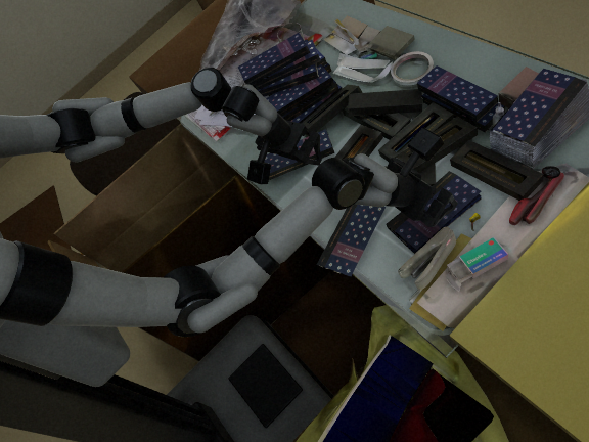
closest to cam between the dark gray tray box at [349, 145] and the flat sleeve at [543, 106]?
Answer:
the flat sleeve
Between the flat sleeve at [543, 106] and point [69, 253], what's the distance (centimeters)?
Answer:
129.7cm
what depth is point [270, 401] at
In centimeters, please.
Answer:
141.4cm
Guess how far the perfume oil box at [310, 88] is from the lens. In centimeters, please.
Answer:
115.0cm
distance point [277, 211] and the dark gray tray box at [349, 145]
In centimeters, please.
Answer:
41.4cm
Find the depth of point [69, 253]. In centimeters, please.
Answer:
146.4cm
